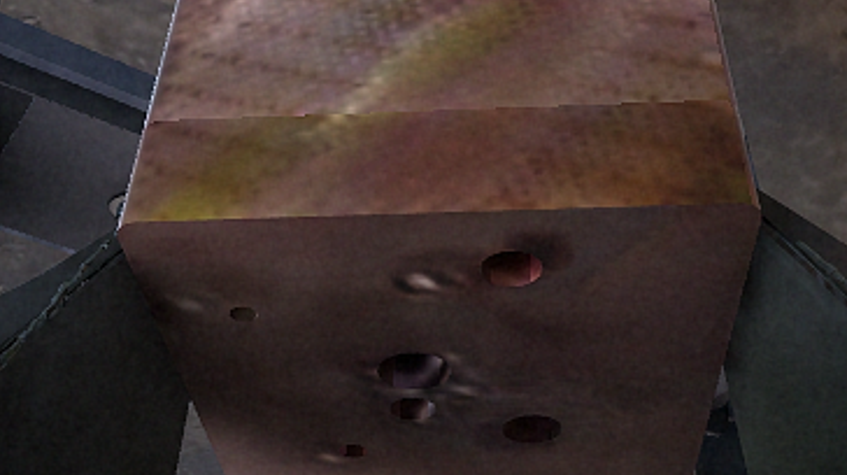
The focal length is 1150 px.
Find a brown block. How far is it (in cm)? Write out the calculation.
Location: (496, 78)
Edge pixels: (123, 202), (751, 171)
Apparent size = √((751 − 123)² + (202 − 171)²) = 629 px
Actual size ≈ 6.4 cm
Depth = focal length × actual size / apparent size = 1150 × 6.4 / 629 = 11.7 cm
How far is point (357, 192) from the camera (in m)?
0.12
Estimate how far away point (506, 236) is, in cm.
11.7
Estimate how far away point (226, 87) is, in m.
0.13
